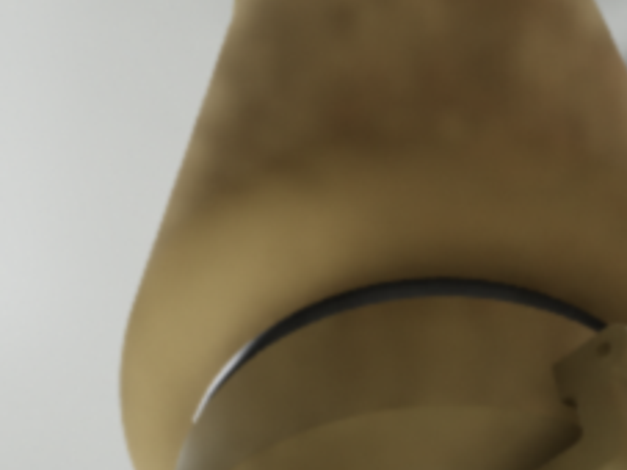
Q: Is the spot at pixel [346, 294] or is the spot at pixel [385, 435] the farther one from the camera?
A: the spot at pixel [346, 294]
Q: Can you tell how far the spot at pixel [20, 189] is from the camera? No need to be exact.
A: ~16 inches
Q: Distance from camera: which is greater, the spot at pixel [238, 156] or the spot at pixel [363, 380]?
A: the spot at pixel [238, 156]
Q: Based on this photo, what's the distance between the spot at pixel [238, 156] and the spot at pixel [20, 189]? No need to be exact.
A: ~10 inches
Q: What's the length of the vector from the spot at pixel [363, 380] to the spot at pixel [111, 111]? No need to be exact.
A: ~11 inches
